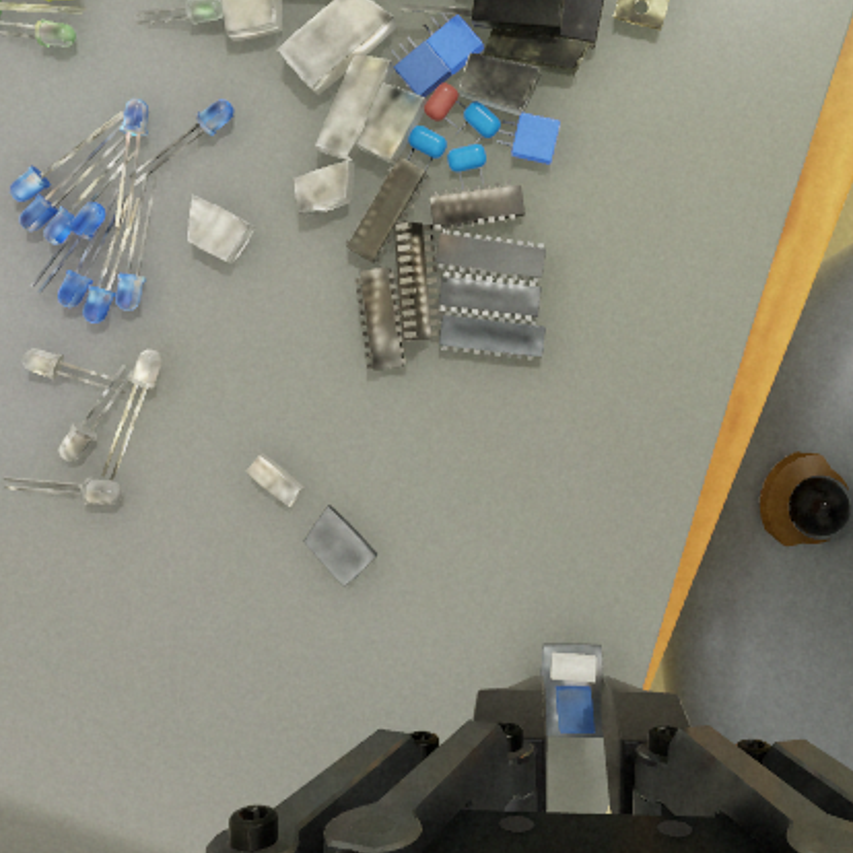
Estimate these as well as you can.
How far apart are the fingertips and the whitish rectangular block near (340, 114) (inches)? 5.5 inches
